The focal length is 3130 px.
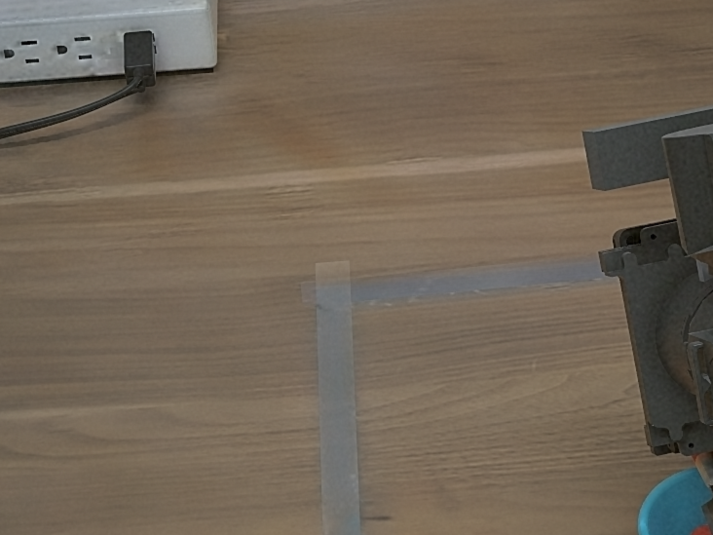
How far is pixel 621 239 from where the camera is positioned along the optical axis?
1356mm

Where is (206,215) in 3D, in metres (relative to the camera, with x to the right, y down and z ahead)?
(-0.080, -0.028, 1.680)

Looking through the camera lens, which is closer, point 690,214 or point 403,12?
point 690,214

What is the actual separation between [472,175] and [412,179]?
1.29 inches

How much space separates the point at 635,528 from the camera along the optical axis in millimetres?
1487

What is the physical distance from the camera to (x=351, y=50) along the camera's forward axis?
178.0cm

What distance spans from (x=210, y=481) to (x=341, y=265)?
16.7cm

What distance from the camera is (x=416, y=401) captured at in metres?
1.56

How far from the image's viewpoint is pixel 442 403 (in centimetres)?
156.0

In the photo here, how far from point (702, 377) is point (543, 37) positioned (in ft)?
1.97

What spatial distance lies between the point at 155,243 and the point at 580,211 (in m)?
0.23

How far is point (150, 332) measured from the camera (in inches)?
63.53

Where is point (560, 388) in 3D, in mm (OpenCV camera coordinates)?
(102, 60, 1562)

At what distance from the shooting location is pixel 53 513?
1.52 meters

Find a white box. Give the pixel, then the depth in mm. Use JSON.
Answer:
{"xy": [86, 6], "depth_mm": 1750}

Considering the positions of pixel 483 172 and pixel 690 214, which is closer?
pixel 690 214

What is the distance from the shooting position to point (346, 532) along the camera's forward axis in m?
1.50

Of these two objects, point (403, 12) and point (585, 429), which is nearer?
point (585, 429)
